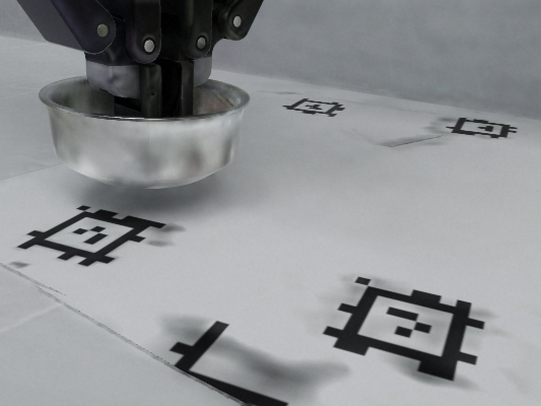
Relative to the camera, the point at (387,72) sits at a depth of eighteen inches.
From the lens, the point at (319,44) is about nineteen inches away.
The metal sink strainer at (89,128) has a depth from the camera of eight inches.
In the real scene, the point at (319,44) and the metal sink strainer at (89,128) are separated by twelve inches, point to point.
